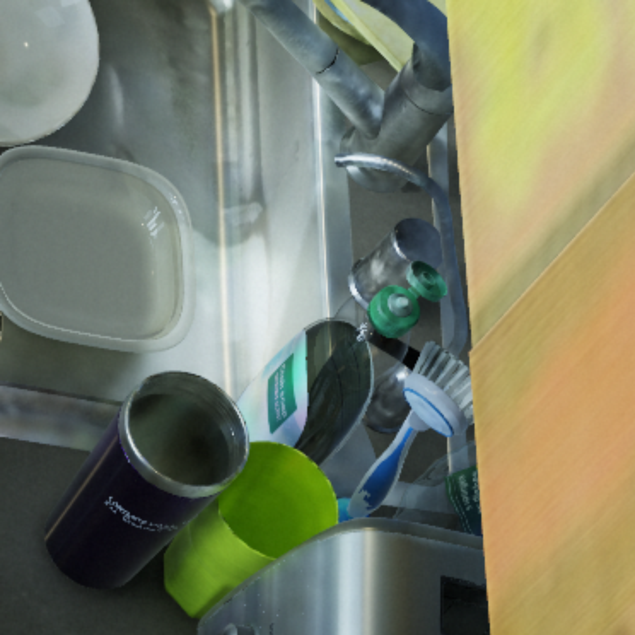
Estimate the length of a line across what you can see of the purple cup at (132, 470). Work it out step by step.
Real size ≈ 7.7 cm
Edges: (100, 438), (187, 525)
Size in pixels = √((187 − 100)² + (525 − 438)²) = 123 px
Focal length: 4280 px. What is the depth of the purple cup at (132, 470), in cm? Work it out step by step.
Distance = focal length × real size / size in pixels = 4280 × 7.7 / 123 = 267.9 cm
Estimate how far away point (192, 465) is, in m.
2.702
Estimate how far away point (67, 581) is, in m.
2.727
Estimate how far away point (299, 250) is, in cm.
299.0
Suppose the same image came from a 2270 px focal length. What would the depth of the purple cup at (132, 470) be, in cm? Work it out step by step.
Distance = focal length × real size / size in pixels = 2270 × 7.7 / 123 = 142.1 cm
